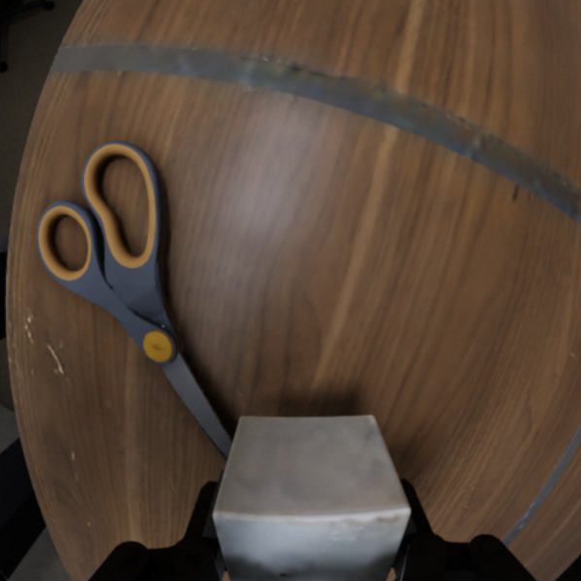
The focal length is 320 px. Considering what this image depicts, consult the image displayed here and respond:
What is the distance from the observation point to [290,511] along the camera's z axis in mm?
72

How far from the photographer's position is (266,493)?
79 millimetres

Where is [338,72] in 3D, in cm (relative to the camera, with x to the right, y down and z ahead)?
(2.4, -11.2, 14.0)

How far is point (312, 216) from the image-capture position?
0.154 metres

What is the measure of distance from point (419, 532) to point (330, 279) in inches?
4.67

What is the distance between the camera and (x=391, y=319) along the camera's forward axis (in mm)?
163

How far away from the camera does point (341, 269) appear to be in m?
0.159

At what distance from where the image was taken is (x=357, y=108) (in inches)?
5.64

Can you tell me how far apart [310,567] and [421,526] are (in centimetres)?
3.9

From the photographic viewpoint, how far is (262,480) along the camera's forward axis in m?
0.084

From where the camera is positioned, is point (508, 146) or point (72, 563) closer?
point (508, 146)

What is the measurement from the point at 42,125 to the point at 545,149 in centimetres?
31.3

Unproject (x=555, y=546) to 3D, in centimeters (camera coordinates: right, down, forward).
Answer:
(33.4, 32.5, 21.8)

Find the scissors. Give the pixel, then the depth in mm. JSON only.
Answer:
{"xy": [120, 273], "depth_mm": 147}

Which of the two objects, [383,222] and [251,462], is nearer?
[251,462]

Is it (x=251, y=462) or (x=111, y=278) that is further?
(x=111, y=278)

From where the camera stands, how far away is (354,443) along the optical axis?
102mm

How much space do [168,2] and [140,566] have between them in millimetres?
260

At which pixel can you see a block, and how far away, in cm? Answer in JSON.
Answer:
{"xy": [293, 486], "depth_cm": 8.2}
